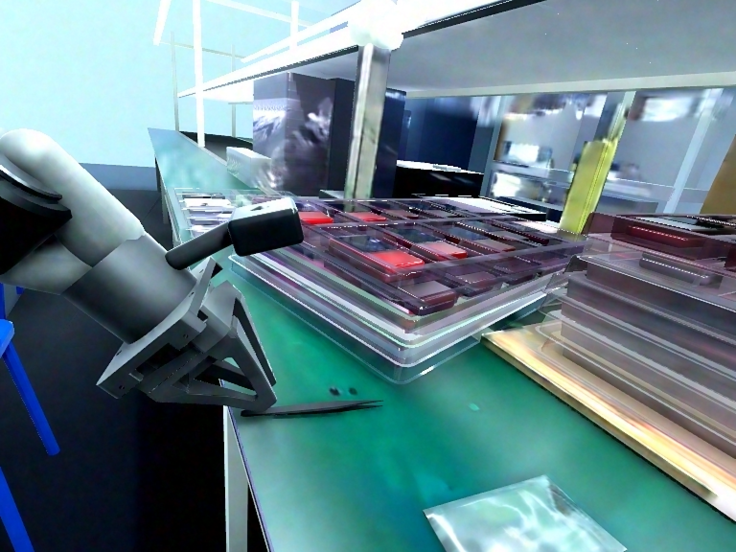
Camera distance of the flat board near (621, 426)? Reply in plain English.
The scene depth at the flat board near (621, 426) is 31.1 cm.
Find the depth of the stacked tray near (583, 272). Reply in plain English.
The estimated depth of the stacked tray near (583, 272) from the camera is 36.3 cm.
In three-dimensional space, how far apart are the dark grey tweezers near (326, 406) and the spot at pixel (255, 529)? Reply in plain English.
The 3D distance between the dark grey tweezers near (326, 406) and the spot at pixel (255, 529) comes to 87.8 cm.
quick check: the spot at pixel (287, 530) or the dark grey tweezers near (326, 406) closer to cam? Reply in plain English.
Between the spot at pixel (287, 530) and the dark grey tweezers near (326, 406), the one that comes first in depth is the spot at pixel (287, 530).
need distance the spot at pixel (523, 485) to the stacked tray near (583, 272)
Reply in plain English.
A string stretched from the spot at pixel (523, 485) to the stacked tray near (583, 272) would measure 20.9 cm.
How distant is the spot at pixel (287, 530) from the flat board near (621, 426)? Reply in plain English.
The flat board near (621, 426) and the spot at pixel (287, 530) sit about 27.4 cm from each other.
